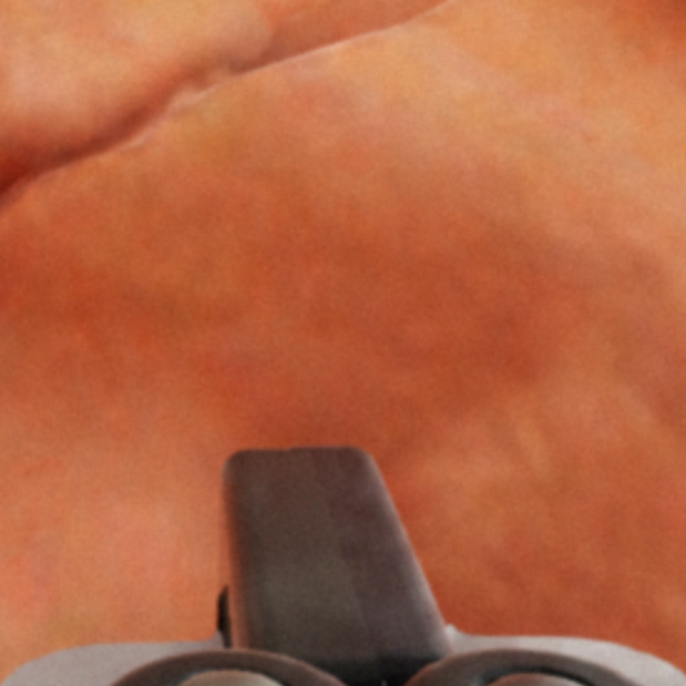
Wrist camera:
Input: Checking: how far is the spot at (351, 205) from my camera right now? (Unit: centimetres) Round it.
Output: around 13 cm
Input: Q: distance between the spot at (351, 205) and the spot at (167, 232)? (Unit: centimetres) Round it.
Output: around 2 cm
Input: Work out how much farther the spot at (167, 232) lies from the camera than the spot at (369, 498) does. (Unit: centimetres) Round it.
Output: around 5 cm
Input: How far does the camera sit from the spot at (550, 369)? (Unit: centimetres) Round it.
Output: around 12 cm
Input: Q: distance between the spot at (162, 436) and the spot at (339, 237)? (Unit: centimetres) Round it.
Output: around 3 cm
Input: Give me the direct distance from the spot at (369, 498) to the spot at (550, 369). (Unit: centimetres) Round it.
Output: around 4 cm
